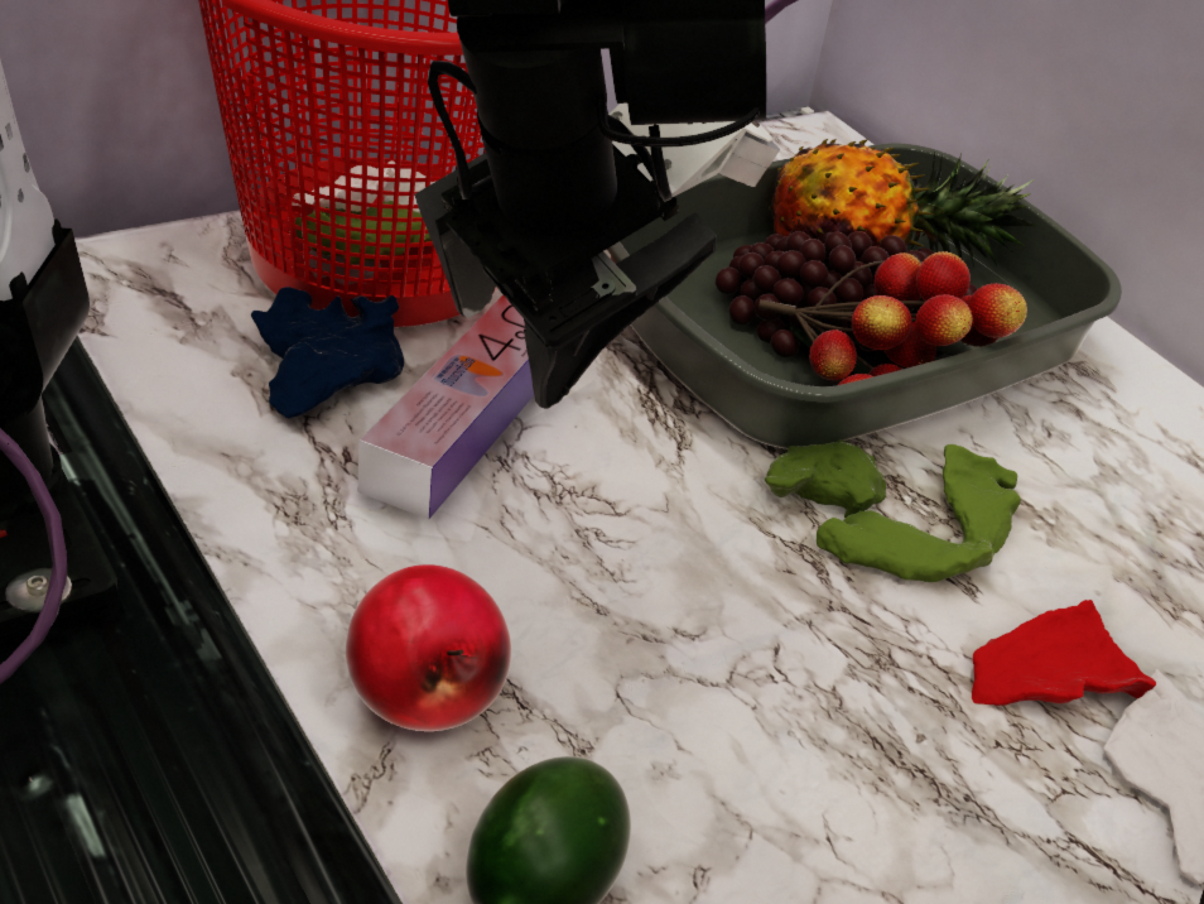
the red apple at (415, 643) measured width: 77 millimetres.
spatial distance the green oval fruit at (548, 850) to the red basket at (283, 249): 484 millimetres.
